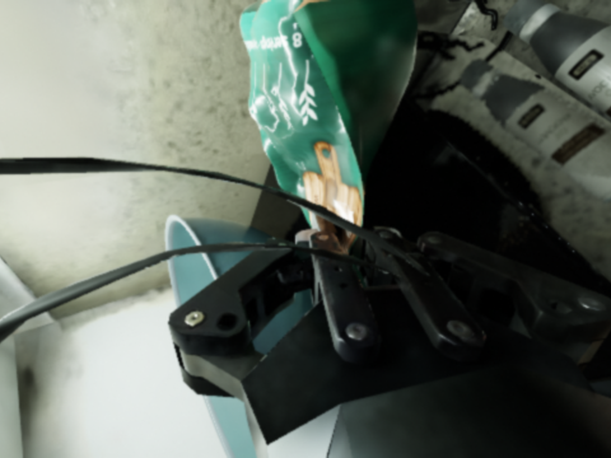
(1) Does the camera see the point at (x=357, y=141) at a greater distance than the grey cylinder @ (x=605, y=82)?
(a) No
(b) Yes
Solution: a
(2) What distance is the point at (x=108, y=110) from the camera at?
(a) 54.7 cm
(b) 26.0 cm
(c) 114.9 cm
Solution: b
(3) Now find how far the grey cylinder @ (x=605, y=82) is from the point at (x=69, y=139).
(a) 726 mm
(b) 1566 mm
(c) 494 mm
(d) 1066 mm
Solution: c
